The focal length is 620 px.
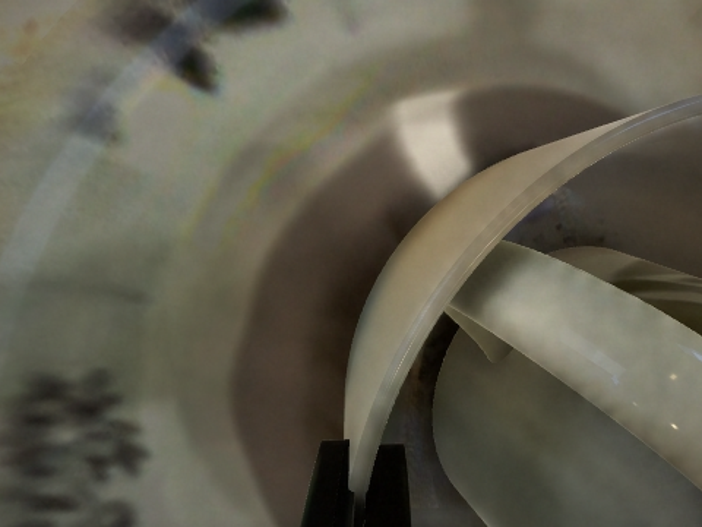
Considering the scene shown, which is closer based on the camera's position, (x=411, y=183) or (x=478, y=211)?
(x=478, y=211)

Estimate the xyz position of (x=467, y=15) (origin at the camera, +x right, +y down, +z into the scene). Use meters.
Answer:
(0.027, -0.057, 0.142)

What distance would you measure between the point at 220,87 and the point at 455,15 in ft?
0.184

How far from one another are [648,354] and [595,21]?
0.352ft

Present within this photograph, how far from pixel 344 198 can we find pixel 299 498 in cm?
8.3

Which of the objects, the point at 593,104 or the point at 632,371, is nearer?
the point at 632,371

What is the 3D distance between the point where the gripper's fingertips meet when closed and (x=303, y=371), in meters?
0.051

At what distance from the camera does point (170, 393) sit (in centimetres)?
15.3

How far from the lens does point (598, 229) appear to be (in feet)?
0.535

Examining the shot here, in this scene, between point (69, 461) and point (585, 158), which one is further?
point (69, 461)

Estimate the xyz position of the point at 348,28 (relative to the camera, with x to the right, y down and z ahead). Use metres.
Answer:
(0.000, -0.051, 0.135)

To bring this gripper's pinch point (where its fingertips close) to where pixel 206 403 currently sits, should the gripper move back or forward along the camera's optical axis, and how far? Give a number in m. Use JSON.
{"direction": "forward", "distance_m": 0.043}

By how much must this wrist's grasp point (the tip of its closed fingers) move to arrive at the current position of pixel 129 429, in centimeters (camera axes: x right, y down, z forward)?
(-5.5, -0.2, 3.7)

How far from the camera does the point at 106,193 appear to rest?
12.9cm

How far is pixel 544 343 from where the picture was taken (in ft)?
0.267

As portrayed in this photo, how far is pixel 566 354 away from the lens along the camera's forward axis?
7.8 centimetres

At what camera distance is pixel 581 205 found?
159mm

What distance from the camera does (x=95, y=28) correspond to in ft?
0.361

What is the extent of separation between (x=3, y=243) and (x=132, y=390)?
0.150 feet

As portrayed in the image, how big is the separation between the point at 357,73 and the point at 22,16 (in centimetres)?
6.7

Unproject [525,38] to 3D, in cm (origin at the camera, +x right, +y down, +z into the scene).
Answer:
(4.3, -5.5, 14.8)

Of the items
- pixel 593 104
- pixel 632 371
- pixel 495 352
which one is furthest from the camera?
pixel 593 104

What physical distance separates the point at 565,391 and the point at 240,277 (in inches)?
3.08

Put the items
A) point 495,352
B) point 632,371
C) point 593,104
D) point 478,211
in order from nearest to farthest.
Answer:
1. point 632,371
2. point 478,211
3. point 495,352
4. point 593,104

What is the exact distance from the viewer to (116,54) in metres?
0.115

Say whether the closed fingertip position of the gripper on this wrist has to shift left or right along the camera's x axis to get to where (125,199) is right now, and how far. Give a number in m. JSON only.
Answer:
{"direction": "left", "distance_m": 0.049}

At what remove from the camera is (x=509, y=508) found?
12.7 centimetres
